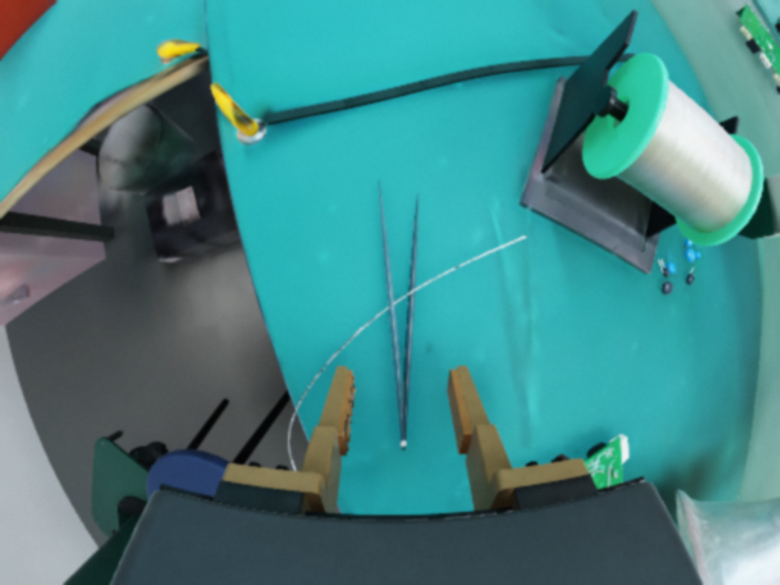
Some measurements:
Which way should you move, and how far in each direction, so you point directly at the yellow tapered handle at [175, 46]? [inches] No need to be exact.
Roughly 6 inches to the left and 7 inches up.
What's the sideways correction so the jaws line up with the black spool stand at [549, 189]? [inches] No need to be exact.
3 inches to the right, approximately.
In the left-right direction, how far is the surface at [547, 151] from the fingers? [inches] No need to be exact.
It comes to 3 inches to the right.
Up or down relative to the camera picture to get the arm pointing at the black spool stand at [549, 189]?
Up in the wrist-cam view.
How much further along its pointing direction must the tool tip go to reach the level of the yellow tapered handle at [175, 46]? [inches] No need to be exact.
4 inches.
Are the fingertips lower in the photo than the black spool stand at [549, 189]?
Yes.
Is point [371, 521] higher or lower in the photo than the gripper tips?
In the photo, point [371, 521] appears lower than the gripper tips.
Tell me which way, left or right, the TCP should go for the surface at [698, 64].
The answer is right.
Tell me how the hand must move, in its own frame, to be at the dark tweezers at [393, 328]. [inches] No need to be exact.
0 inches to the left, 0 inches up and 1 inch forward in the gripper frame.
